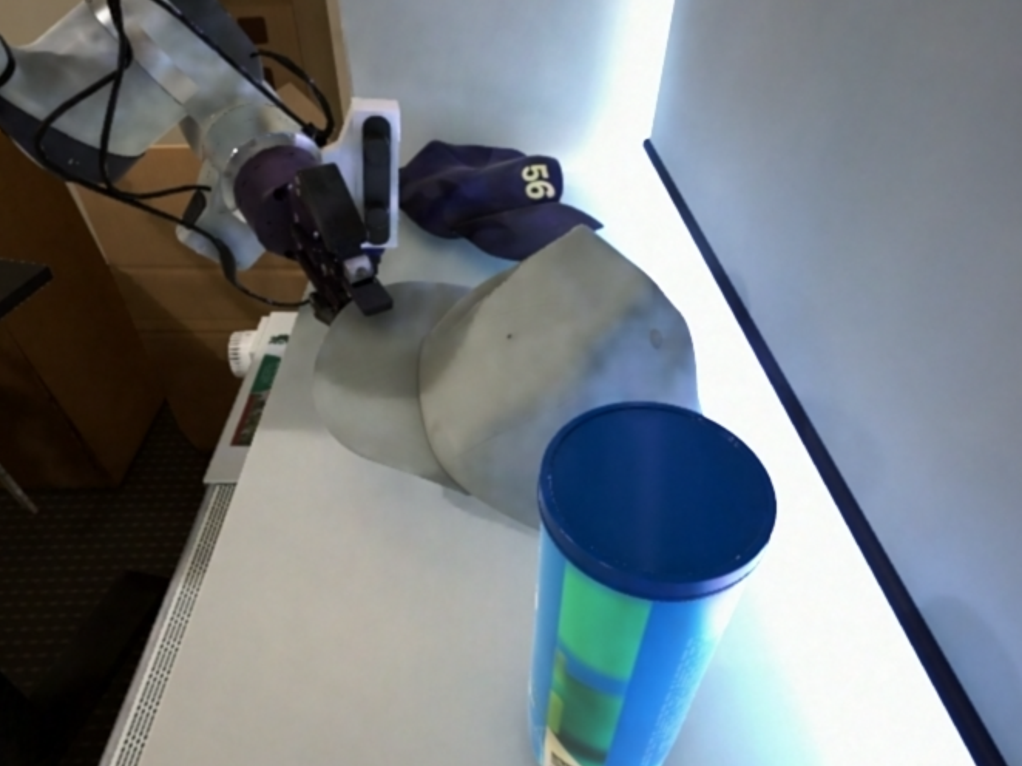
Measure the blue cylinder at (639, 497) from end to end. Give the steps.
Physical size ≈ 7.6 cm
Edge pixels: (540, 472), (774, 531)
Size in pixels = √((774 − 540)² + (531 − 472)²) = 241 px
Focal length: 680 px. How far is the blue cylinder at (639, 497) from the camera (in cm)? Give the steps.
Distance from the camera = focal length × physical size ÷ size in pixels = 680 × 7.6 ÷ 241 = 21.4 cm
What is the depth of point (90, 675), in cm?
106.0
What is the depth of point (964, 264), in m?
0.34
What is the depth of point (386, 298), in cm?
45.3
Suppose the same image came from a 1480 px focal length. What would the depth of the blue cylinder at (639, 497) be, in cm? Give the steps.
Distance from the camera = focal length × physical size ÷ size in pixels = 1480 × 7.6 ÷ 241 = 46.7 cm
